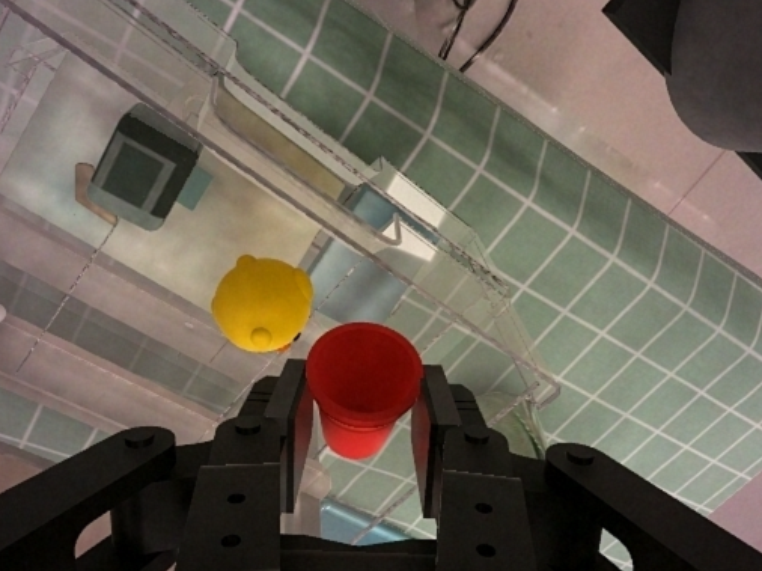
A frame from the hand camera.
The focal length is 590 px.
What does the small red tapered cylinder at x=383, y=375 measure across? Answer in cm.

2.8cm.

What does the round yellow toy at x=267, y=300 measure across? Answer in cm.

3.3cm.

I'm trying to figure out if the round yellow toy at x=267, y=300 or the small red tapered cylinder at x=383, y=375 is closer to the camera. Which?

The small red tapered cylinder.

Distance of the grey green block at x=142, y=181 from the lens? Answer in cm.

17.4cm.

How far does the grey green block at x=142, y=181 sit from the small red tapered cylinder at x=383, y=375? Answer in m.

0.092m.

